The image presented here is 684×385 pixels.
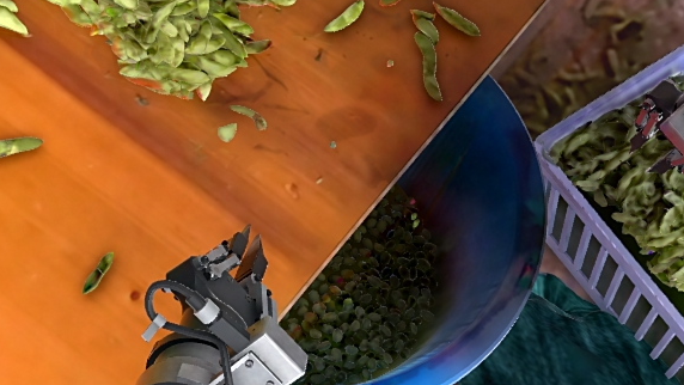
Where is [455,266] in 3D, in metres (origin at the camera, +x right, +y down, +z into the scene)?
(0.105, 0.068, 1.876)

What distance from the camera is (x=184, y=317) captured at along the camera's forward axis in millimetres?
1396

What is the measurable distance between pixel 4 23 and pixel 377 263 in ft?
1.471

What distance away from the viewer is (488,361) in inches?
92.51

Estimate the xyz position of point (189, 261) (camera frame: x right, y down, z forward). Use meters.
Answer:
(-0.106, 0.048, 1.412)

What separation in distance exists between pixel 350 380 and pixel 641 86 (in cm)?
75.2

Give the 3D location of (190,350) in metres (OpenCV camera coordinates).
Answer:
(-0.100, 0.104, 1.336)

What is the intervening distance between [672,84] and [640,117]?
0.148ft

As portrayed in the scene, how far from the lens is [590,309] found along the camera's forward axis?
2.445 m

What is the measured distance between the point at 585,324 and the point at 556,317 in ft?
0.117

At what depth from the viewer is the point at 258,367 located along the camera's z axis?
4.224ft

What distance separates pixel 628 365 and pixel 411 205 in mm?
543

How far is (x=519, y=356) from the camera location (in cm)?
235.0

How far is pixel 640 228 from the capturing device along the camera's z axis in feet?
7.376

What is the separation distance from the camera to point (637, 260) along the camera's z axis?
91.94 inches

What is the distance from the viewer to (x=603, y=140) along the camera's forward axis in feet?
7.679

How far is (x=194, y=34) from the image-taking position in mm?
1630
